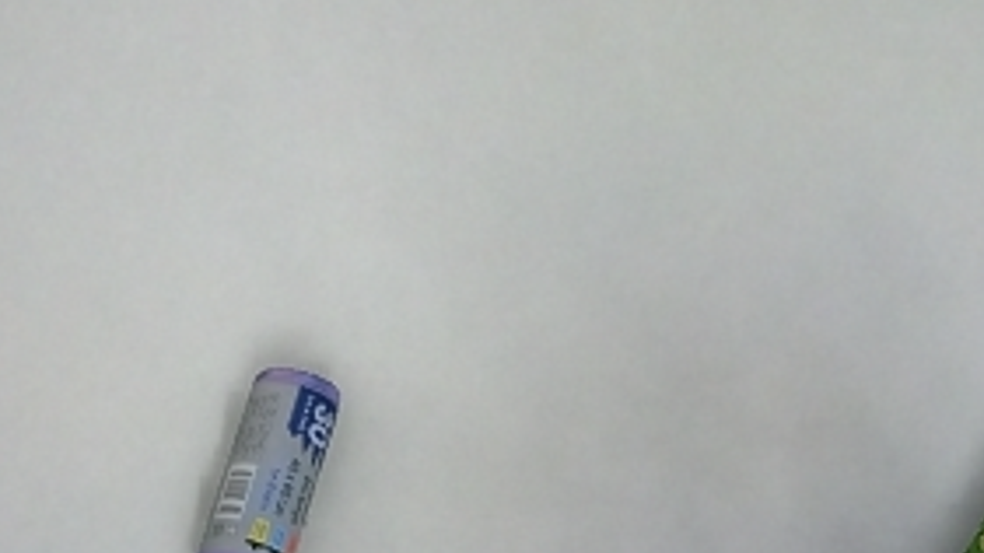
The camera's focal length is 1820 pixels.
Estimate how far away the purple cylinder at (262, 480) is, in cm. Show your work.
Real size: about 4.7 cm
Opposite edges: (224, 469), (314, 496)
Apparent size = sqrt((314 - 224)^2 + (496 - 469)^2) = 94 px
Depth = focal length * real size / apparent size = 1820 * 4.7 / 94 = 91.0 cm
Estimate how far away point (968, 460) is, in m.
0.939
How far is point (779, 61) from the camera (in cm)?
106.6
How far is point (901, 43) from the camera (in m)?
1.067
